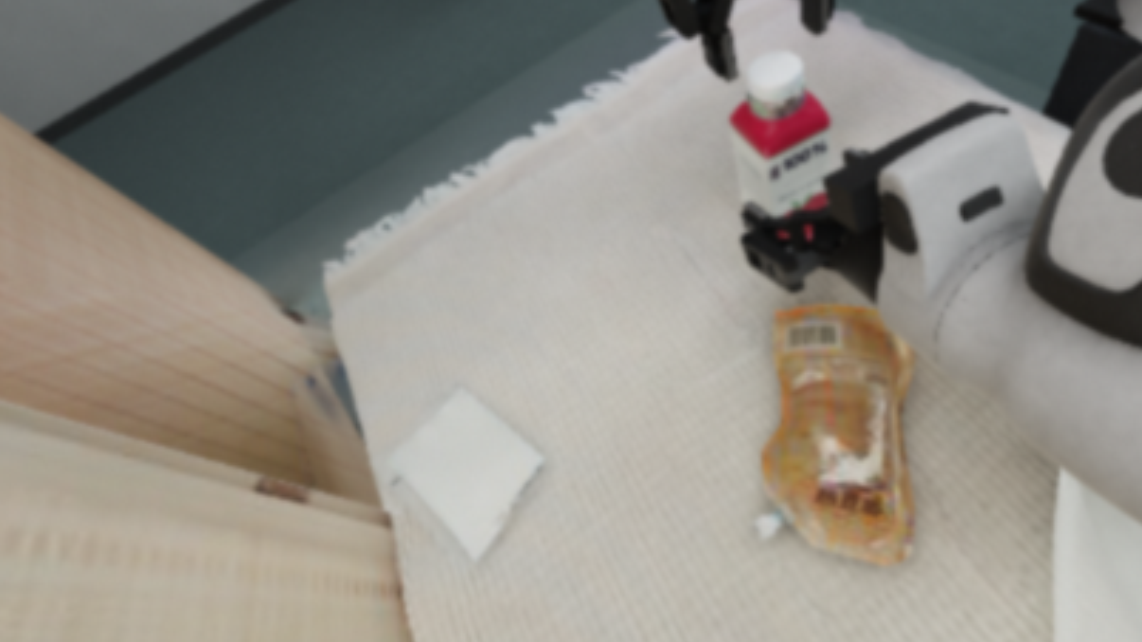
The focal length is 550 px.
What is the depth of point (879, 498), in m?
0.37
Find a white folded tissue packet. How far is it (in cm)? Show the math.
Position in the image: (430, 458)
Edge pixels: (415, 519), (508, 426)
Span in the image = √((508 - 415)² + (519 - 426)²) = 132 px
Real span ≈ 11.0 cm
Distance from the camera = focal length · real span / span in the image = 550 · 11.0 / 132 = 45.8 cm
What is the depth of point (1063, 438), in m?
0.21
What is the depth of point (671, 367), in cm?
48.7
